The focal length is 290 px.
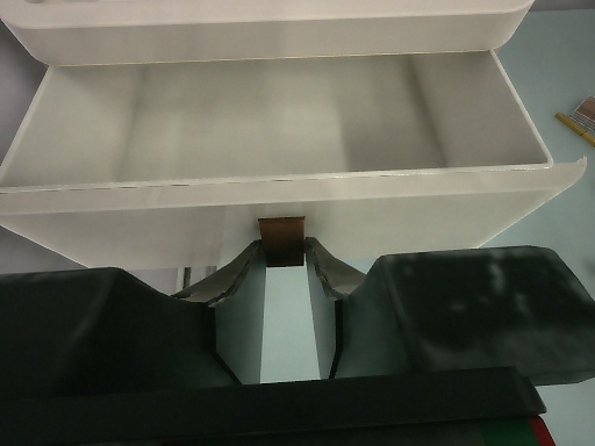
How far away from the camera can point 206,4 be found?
142mm

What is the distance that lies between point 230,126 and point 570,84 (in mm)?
583

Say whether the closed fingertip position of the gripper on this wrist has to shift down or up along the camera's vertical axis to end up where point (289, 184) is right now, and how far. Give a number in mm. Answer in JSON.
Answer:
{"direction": "up", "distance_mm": 22}

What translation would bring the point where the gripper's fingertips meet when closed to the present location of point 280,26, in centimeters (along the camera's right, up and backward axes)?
(-0.1, 10.2, -0.3)

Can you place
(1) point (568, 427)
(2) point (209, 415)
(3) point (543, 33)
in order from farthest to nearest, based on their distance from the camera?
(3) point (543, 33) → (1) point (568, 427) → (2) point (209, 415)

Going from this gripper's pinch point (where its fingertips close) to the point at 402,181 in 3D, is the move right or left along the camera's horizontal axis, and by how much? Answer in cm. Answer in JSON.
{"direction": "right", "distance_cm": 5.1}

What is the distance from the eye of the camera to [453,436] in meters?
0.022

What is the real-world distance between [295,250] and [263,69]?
186 millimetres

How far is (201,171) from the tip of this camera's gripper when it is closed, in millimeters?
99

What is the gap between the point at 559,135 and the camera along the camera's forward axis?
1.429ft

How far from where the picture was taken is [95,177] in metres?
0.184

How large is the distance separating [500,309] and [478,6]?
0.176 m

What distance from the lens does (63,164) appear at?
0.518 feet

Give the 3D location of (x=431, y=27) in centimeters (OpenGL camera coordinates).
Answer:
(6.7, 9.8, -14.8)

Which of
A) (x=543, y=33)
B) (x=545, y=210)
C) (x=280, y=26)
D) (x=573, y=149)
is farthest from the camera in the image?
(x=543, y=33)

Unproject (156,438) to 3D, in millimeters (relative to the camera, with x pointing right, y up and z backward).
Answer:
(-10, -16, -21)

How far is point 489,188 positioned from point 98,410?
0.140m

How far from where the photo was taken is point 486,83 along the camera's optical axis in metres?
0.164

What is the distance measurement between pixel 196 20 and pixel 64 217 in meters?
0.107

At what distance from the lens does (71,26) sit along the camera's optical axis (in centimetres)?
13.8

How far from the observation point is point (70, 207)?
0.118 metres

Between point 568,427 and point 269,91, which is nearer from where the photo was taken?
point 269,91

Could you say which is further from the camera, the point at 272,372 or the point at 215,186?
the point at 272,372

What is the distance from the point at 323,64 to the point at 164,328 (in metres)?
0.267

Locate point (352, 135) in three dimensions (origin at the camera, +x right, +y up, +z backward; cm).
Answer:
(4.1, 6.6, -22.1)

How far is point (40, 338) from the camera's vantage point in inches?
1.06

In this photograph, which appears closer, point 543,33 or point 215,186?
point 215,186
